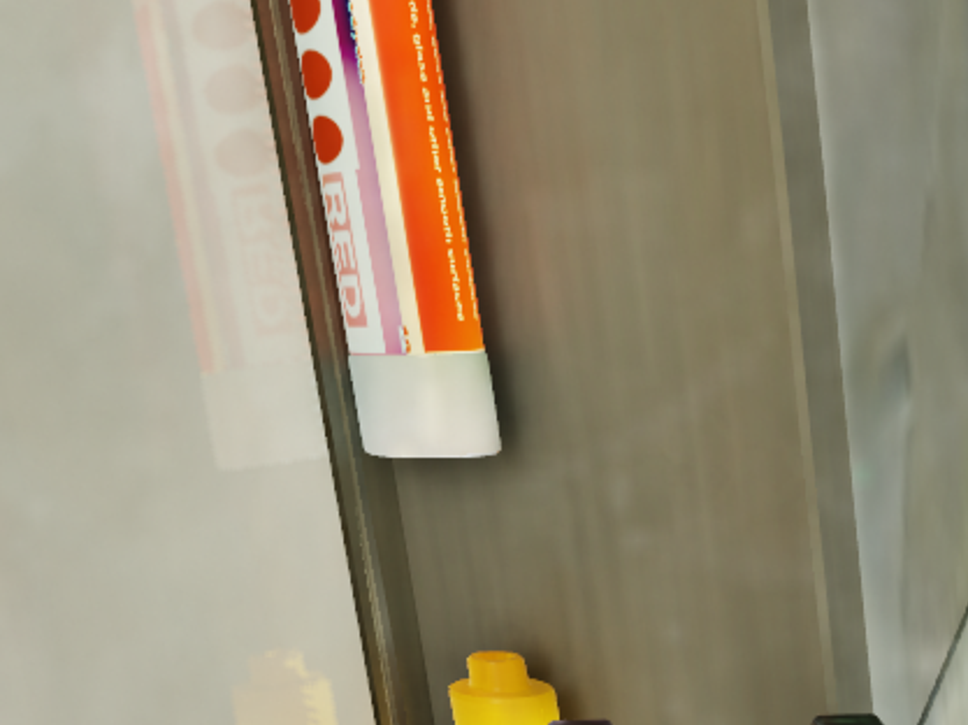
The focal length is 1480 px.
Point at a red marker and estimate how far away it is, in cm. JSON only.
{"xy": [363, 3], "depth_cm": 21.8}
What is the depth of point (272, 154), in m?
0.229
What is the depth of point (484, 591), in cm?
25.4
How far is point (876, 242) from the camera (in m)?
0.658
